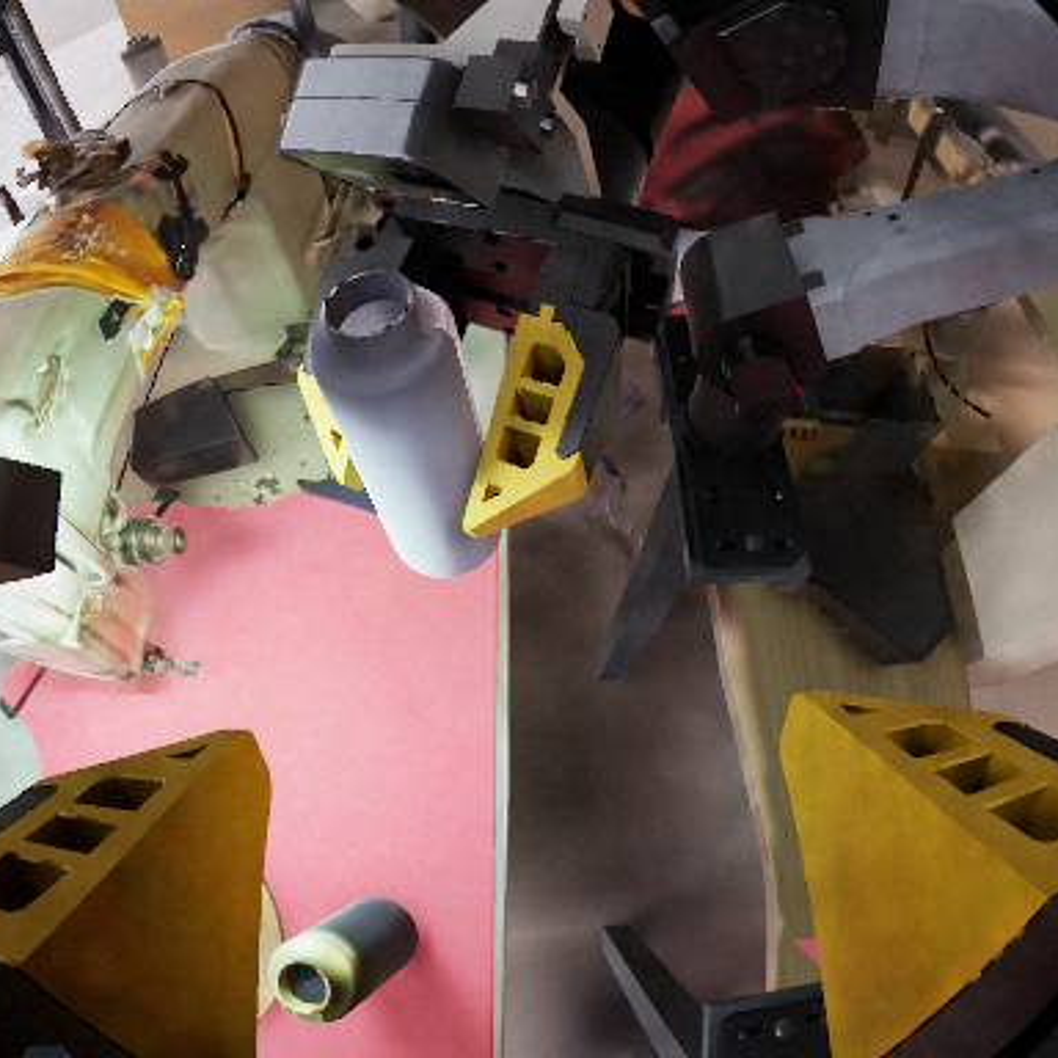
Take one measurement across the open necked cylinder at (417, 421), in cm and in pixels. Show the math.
Actual size ≈ 3.3 cm
Edge pixels: (344, 440), (476, 407)
Size in pixels = √((476 - 344)² + (440 - 407)²) = 136 px
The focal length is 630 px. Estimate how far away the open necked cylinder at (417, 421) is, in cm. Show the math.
Depth = focal length × actual size / size in pixels = 630 × 3.3 / 136 = 15.3 cm
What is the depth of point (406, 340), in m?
0.124
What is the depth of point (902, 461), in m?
0.614
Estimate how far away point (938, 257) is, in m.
0.218
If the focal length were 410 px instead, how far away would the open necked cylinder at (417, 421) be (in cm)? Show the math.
Depth = focal length × actual size / size in pixels = 410 × 3.3 / 136 = 9.9 cm
